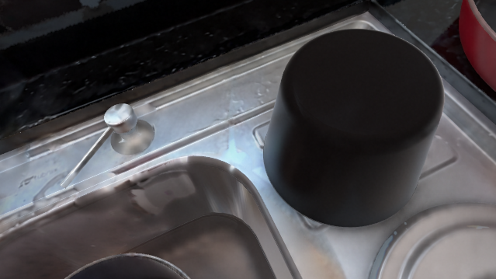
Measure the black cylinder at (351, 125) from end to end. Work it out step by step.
Real span: about 15.4 cm
Edge pixels: (319, 223), (383, 31)
Apparent span = sqrt((383 - 319)^2 + (223 - 31)^2) = 202 px
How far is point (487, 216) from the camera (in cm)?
24.3
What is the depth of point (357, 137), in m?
0.181
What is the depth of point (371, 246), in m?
0.247
